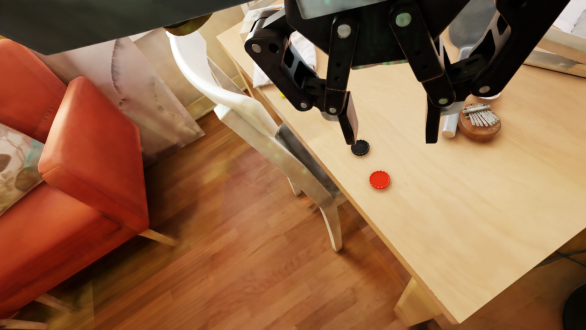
For this photo, is the white chair at <187, 47> or the red disc at <383, 179> closer to the camera?
Answer: It looks like the red disc is nearer.
Give the depth of the brown rounded gadget at <478, 126> relative to the camera.
Answer: Looks like 41.9 centimeters.
Where along the depth axis is the point at <384, 209>, counting from the camera?
Answer: Estimated at 40.6 centimeters.
Depth of the point at <175, 319> from the viewer?
Answer: Maybe 114.5 centimeters.
